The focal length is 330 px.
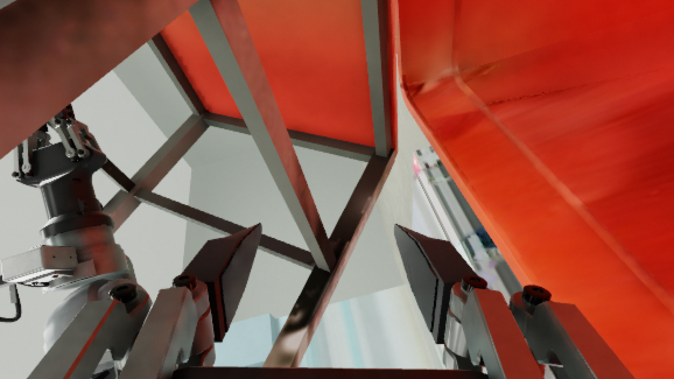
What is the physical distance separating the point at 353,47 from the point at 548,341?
356mm

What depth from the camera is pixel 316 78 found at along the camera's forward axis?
1.399ft

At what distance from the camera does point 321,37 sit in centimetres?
37.5

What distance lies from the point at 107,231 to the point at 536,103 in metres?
0.52

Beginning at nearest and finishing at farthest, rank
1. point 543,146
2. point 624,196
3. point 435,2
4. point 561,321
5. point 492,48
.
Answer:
point 561,321 < point 624,196 < point 543,146 < point 435,2 < point 492,48

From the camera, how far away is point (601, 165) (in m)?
0.31

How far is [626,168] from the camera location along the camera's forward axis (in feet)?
0.98

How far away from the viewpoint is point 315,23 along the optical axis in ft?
1.19

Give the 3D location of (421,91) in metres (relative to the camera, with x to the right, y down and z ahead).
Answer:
(0.118, -0.138, 0.470)

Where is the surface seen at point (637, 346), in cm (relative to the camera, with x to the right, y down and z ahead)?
(19.8, 10.4, 22.2)

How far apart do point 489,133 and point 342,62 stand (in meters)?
0.19

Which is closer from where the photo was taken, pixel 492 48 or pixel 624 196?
pixel 624 196

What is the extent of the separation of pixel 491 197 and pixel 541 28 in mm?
253

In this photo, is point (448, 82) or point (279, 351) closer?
point (279, 351)

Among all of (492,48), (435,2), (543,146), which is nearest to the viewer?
(543,146)

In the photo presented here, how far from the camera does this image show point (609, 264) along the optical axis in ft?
0.85

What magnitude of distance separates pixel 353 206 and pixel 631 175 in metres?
0.27

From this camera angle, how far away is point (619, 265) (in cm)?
25.7

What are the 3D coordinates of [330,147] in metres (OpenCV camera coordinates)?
(-0.010, -0.063, 0.498)

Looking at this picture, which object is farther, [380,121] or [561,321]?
[380,121]

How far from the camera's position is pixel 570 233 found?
28.3 centimetres

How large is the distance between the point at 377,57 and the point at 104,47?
0.28 m

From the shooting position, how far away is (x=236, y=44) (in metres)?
0.16
